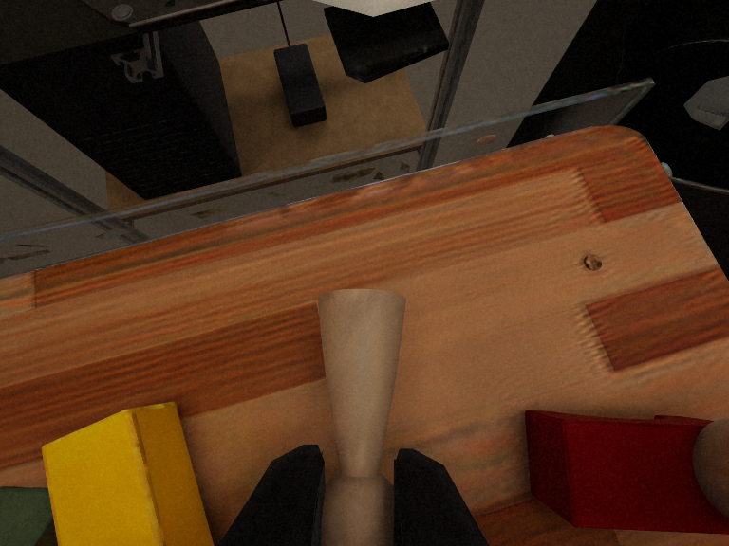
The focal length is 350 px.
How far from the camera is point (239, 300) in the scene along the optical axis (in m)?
0.15

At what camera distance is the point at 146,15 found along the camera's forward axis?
6.32 inches

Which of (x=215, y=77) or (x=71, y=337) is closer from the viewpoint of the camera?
(x=71, y=337)

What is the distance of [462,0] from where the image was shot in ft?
1.17

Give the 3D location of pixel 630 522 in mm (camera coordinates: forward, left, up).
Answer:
(102, -77, -72)

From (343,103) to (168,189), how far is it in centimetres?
32.3

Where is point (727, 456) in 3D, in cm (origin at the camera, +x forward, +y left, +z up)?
(9.7, -9.9, -5.0)

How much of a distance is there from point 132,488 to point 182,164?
496 millimetres

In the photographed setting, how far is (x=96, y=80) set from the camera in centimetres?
35.8

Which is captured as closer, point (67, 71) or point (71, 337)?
point (71, 337)

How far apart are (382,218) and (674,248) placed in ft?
0.43

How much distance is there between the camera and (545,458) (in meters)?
0.12

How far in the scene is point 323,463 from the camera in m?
0.08

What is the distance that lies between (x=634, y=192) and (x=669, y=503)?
0.13 metres

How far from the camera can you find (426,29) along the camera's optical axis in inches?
8.40

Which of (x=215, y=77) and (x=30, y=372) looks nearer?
(x=30, y=372)

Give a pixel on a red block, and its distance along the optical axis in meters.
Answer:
(602, 451), 0.107 meters

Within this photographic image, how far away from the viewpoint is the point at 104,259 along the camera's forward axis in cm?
15.7
